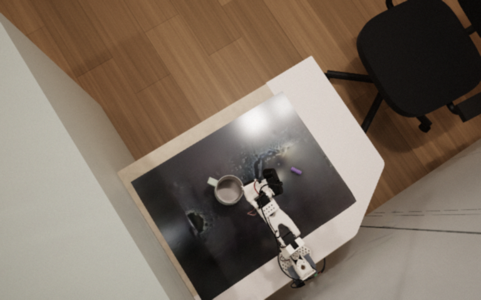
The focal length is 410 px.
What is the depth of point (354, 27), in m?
2.28
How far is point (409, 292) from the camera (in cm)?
94.1
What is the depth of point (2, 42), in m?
1.09
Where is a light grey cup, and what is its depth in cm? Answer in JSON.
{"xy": [224, 185], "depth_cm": 134.8}
